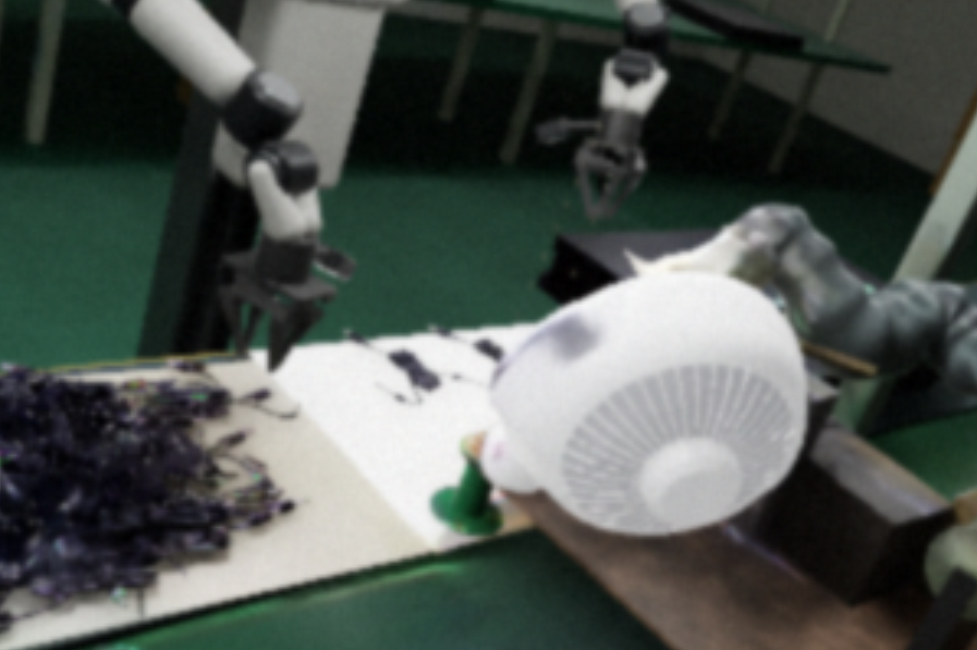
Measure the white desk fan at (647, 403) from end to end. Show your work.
True size ~ 26.7 cm
Opposite edges: (490, 403), (806, 403)
Apparent size = 806 - 490 = 316 px
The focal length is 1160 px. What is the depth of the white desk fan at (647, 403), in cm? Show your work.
Distance from the camera = focal length * true size / apparent size = 1160 * 26.7 / 316 = 98.0 cm
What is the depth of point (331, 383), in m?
1.311
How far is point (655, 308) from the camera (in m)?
0.946
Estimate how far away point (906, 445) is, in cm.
169.2
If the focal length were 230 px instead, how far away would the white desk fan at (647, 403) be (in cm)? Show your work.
Distance from the camera = focal length * true size / apparent size = 230 * 26.7 / 316 = 19.4 cm
